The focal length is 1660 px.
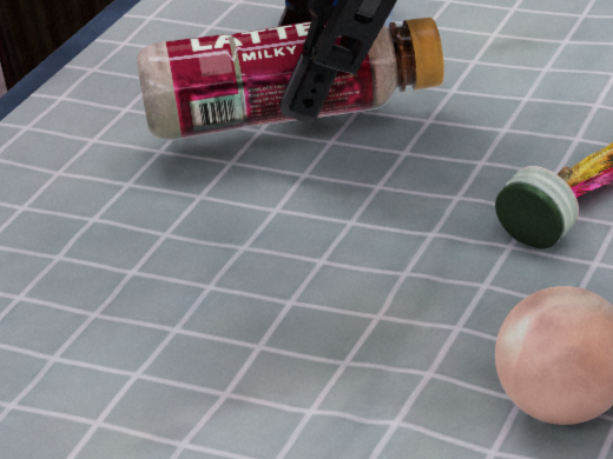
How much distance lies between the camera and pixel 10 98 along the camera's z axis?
3.523 feet

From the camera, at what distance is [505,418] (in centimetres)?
75.4

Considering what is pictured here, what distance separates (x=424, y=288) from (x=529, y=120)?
17.8 cm

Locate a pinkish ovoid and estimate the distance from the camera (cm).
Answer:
[539,352], 71.1 cm

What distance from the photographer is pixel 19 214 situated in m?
0.95

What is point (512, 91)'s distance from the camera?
1.01 metres

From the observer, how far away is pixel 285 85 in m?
0.93

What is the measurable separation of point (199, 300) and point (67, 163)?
0.570 ft

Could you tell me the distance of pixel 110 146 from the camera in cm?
100.2

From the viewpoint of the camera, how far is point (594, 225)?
2.874ft

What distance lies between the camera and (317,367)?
2.629ft

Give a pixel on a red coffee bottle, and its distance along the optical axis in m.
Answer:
(249, 79), 0.931 m

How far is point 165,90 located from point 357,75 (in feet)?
0.35

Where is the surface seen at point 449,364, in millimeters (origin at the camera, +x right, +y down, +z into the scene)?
(68, 64, 787)

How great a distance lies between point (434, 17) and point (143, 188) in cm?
25.8

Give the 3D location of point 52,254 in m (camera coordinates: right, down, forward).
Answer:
(-0.137, 0.014, 0.910)
